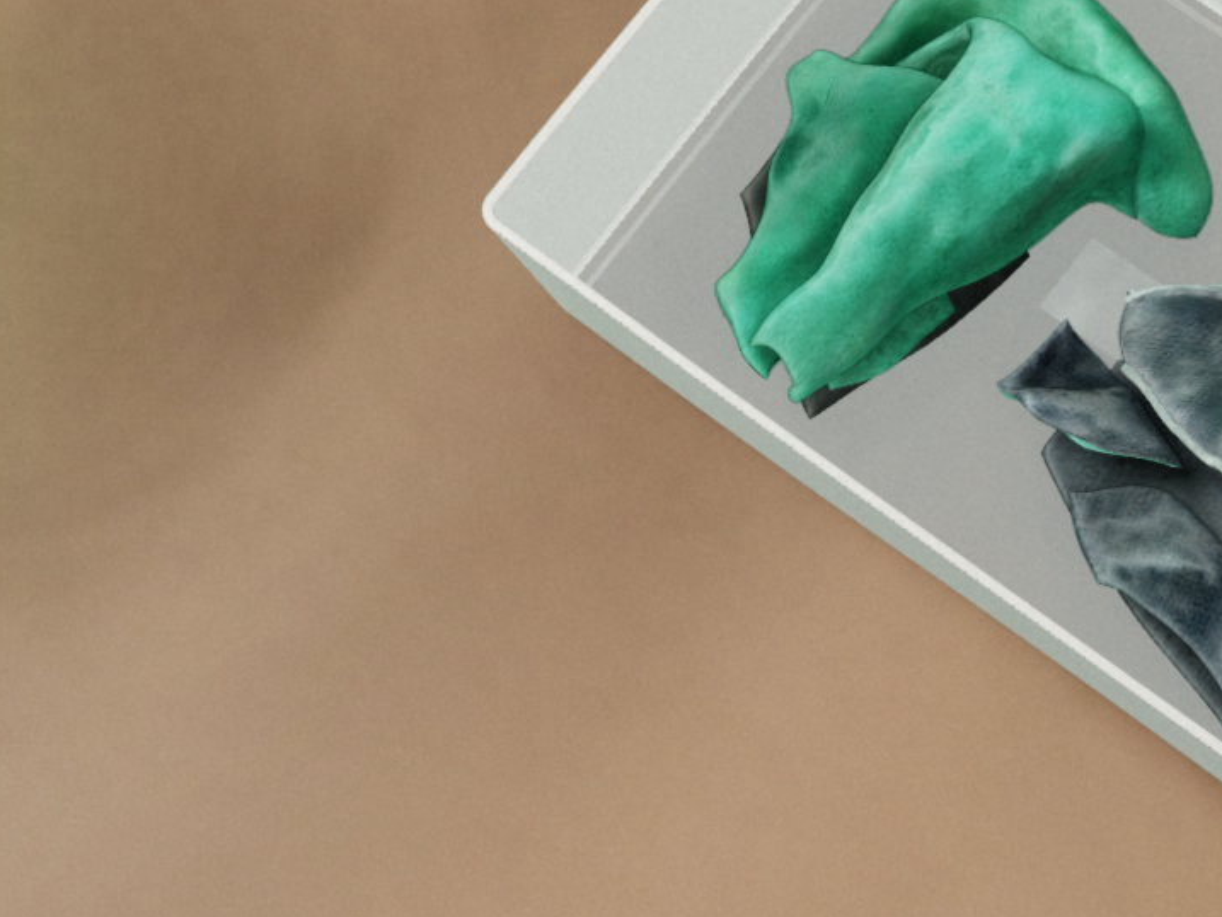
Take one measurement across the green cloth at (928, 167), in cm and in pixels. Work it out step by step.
Physical size ≈ 15.3 cm
Endpoints: (738, 257), (1153, 63)
Size in the image = √((1153 − 738)² + (257 − 63)²) = 458 px
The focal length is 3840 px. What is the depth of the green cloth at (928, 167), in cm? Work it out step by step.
Distance = focal length × physical size / size in the image = 3840 × 15.3 / 458 = 128.3 cm
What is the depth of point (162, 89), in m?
1.355
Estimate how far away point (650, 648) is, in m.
1.285
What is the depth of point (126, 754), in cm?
130.1
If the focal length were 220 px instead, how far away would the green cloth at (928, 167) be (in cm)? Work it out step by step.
Distance = focal length × physical size / size in the image = 220 × 15.3 / 458 = 7.3 cm
